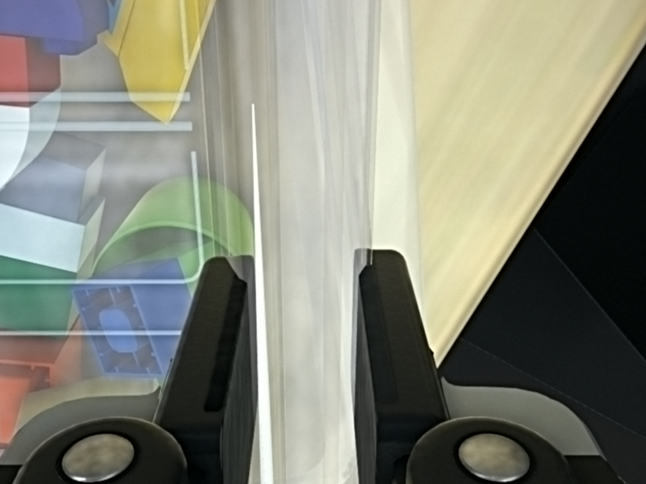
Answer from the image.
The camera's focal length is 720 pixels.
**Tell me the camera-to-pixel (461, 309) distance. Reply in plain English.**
Estimated at 31.4 cm.

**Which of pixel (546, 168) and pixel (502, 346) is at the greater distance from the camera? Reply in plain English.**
Pixel (502, 346) is further.

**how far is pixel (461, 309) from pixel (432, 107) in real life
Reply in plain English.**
Just about 9.1 cm.

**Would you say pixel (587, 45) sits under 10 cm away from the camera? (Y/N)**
N

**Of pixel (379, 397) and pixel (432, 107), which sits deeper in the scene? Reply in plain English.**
It's pixel (432, 107).

